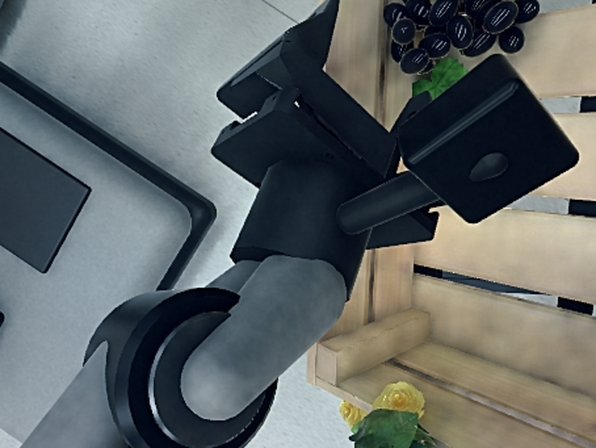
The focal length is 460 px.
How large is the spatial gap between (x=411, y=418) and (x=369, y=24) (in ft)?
0.916

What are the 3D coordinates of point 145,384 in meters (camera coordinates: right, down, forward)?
(-0.046, 0.048, 0.138)

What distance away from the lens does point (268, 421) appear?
0.882m

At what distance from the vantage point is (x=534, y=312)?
35.7 centimetres

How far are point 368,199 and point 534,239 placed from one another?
0.777ft

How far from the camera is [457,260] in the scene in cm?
40.2

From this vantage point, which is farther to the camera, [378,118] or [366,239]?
[378,118]

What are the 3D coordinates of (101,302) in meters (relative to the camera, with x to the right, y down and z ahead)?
(-0.285, 0.115, 0.669)

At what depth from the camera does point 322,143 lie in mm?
185

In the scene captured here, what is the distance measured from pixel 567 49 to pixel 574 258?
0.151 meters

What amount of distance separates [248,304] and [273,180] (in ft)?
0.214

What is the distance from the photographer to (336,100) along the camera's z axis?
0.632 ft

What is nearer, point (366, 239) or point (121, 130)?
point (366, 239)

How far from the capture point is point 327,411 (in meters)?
0.864

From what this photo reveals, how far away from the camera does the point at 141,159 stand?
743mm

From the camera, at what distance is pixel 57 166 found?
2.112ft

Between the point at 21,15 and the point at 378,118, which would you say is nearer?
the point at 378,118
